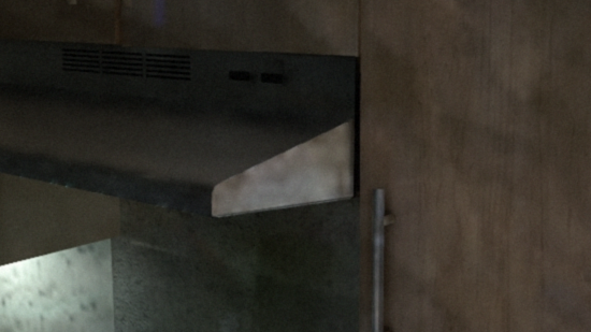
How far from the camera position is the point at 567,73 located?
0.75 metres

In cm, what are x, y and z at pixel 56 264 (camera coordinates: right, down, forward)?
(-49.7, 20.6, 181.9)

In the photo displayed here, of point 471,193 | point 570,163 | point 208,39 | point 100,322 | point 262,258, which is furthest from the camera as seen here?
point 100,322

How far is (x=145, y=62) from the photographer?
1113 mm

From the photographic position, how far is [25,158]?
105.7 centimetres

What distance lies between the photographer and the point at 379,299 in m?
0.89

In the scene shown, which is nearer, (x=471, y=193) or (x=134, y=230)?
(x=471, y=193)

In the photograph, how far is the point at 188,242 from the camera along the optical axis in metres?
1.54

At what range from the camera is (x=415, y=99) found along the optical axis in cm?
85.5

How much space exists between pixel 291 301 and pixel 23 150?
1.726 feet

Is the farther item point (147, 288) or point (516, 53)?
point (147, 288)

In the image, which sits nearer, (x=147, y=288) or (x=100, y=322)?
(x=147, y=288)

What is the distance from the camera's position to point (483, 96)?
804 millimetres

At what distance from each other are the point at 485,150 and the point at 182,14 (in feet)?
1.43

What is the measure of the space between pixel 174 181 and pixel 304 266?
0.52 metres

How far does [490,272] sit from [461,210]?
66 millimetres

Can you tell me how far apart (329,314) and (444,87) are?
0.62m

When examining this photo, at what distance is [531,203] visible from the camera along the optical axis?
78.8 cm

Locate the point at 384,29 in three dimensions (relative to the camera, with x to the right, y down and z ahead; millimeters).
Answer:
(90, -138, 867)

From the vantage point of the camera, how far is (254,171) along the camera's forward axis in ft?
2.86

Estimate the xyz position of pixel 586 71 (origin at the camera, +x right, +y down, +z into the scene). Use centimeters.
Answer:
(25.2, -8.2, 73.5)

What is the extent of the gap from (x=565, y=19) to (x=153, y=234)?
40.53 inches

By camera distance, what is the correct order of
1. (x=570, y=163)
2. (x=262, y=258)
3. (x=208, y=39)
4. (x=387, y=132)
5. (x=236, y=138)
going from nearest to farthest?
1. (x=570, y=163)
2. (x=387, y=132)
3. (x=236, y=138)
4. (x=208, y=39)
5. (x=262, y=258)
